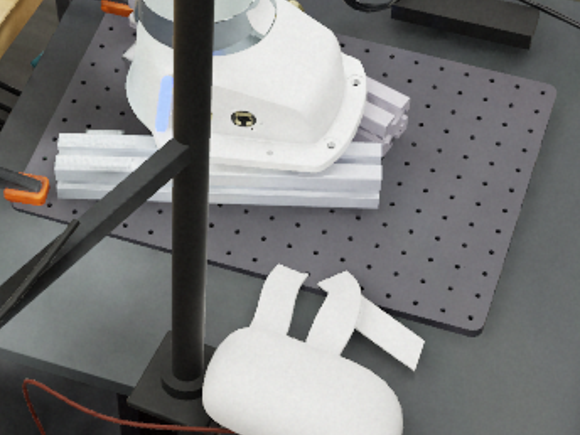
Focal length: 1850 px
How far into the scene is the headset seen at x=248, y=390, counting from the camera in m? Reply in plain English.
About 1.54 m.
Give me the depth of the spot at pixel x=484, y=339. Report lengths in m. Reply in plain English.
The depth is 1.66 m.
Need to know if the spot at pixel x=439, y=344 is further from the camera than the spot at pixel x=4, y=85.
no
In this picture, how far from the camera is the spot at pixel x=69, y=53 in m? Reply in plain English.
1.86 m or so.
Less than 3 m from the camera: is that where the spot at pixel x=469, y=164 is?
yes
Camera-to-spot at pixel x=253, y=253 range in m? Reply in plain English.
1.70 m.
